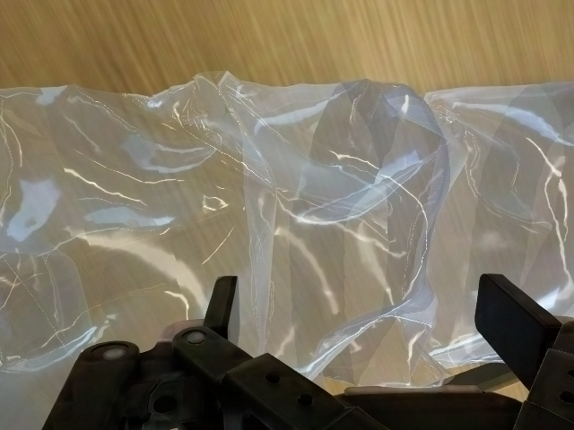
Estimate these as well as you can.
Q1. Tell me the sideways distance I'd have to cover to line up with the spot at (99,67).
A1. Left by 4.5 in.

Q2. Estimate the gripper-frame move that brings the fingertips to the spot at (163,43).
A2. Left by 3.2 in; up by 3.6 in; forward by 3.1 in.

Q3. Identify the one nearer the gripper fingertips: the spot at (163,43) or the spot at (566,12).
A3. The spot at (163,43).

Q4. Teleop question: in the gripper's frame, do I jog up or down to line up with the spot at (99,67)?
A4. Up.

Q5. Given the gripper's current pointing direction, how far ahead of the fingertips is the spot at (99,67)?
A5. 3.1 in.

